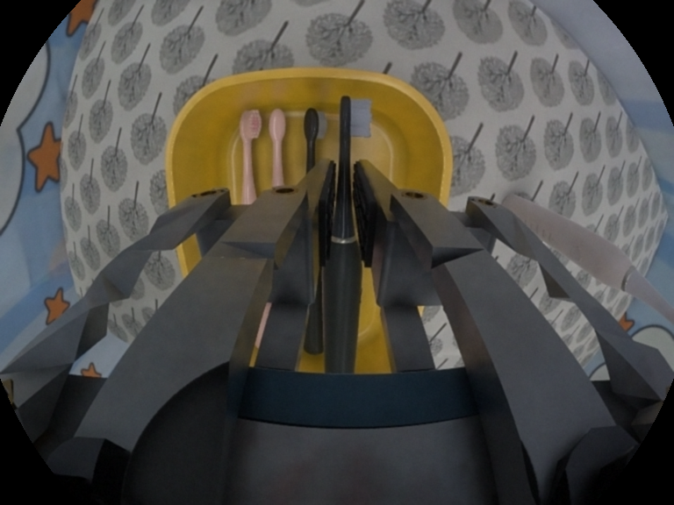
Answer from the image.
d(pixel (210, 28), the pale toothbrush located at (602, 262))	32 centimeters.
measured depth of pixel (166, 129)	16 centimeters.
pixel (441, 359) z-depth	27 centimeters.
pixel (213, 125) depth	14 centimeters.
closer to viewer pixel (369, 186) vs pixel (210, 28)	Pixel (369, 186).
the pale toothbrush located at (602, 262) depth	8 centimeters.
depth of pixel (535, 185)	18 centimeters.
